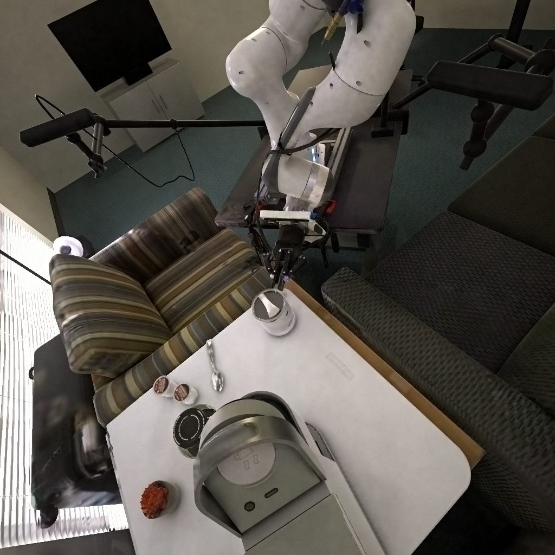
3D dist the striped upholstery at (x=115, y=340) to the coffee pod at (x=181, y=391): 13.4 inches
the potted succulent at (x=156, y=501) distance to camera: 21.8 inches
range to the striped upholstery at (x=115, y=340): 34.8 inches
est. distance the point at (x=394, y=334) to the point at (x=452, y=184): 59.9 inches
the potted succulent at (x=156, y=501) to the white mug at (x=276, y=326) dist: 16.5 inches
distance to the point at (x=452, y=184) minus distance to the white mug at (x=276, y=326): 42.9 inches
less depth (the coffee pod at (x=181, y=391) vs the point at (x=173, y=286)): The coffee pod at (x=181, y=391)
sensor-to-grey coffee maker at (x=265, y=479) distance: 11.8 inches
